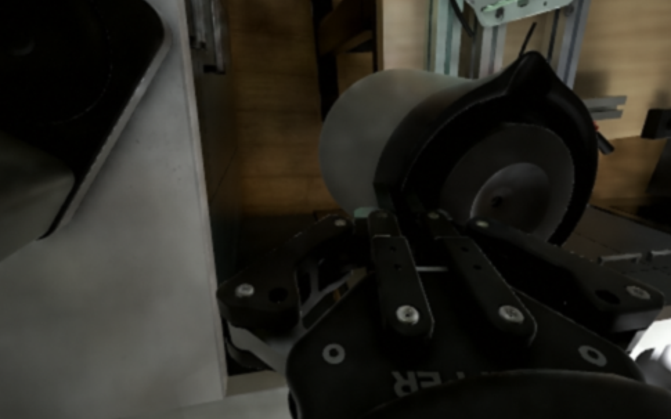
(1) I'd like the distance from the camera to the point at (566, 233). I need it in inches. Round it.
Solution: 7 inches.
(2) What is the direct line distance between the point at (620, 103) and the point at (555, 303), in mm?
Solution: 654 millimeters.
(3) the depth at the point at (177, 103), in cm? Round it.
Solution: 31 centimeters.
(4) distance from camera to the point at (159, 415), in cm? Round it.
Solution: 46 centimeters.
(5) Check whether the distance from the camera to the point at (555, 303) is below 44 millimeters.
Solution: No.
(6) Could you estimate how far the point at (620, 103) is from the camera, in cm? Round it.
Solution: 53 centimeters.
